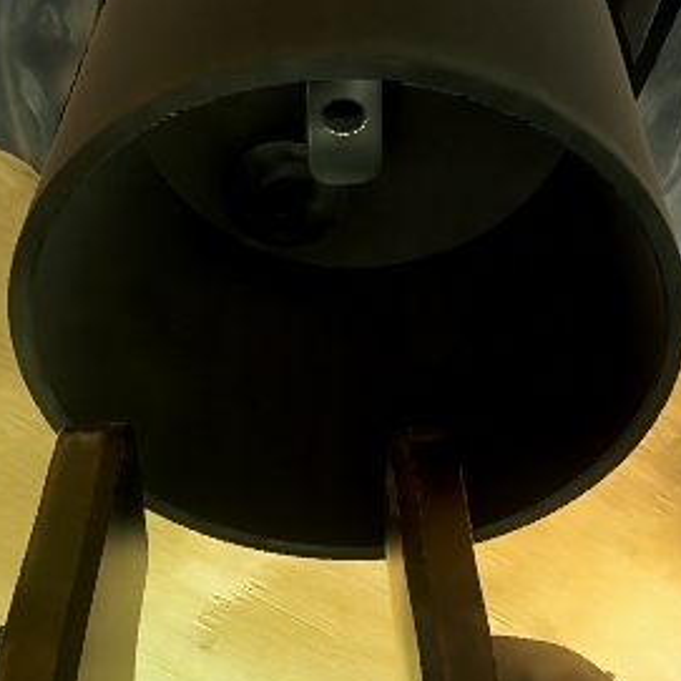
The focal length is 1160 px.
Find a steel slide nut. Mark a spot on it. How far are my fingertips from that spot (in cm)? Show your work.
Where the fingertips would meet: pixel (265, 474), depth ≈ 12.7 cm
Steel slide nut: pixel (355, 154), depth ≈ 18.2 cm
Forward = object depth − fingertip depth = 18.2 − 12.7 = 5.5 cm
Right of the fingertips ≈ 1.1 cm
Down from the fingertips ≈ -4.4 cm
Total distance = √(forward² + right² + down²) = √(5.5² + 1.1² + (-4.4)²) = 7.1 cm
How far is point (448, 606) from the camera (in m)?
0.101
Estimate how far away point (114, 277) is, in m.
0.168
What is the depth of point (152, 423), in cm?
16.2
